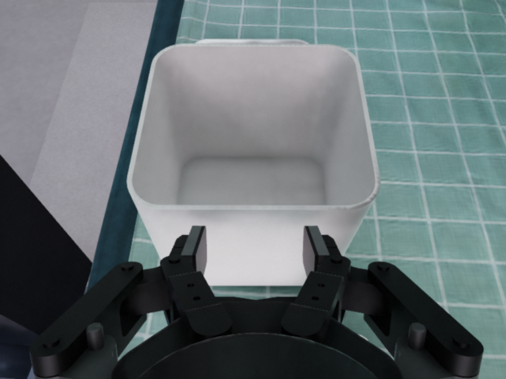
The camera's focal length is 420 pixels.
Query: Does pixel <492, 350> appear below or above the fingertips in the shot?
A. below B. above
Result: A
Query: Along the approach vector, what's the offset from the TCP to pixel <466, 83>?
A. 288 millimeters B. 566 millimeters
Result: A
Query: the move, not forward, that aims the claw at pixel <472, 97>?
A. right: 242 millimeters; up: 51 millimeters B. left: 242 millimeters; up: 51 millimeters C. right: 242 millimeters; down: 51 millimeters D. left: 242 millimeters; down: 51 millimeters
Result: A
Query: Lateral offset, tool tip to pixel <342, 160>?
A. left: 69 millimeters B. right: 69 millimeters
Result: B
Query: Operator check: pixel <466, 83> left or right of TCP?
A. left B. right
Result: B
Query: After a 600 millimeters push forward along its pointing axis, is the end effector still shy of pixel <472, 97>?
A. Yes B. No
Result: B
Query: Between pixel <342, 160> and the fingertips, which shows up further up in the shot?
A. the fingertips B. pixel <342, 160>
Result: B
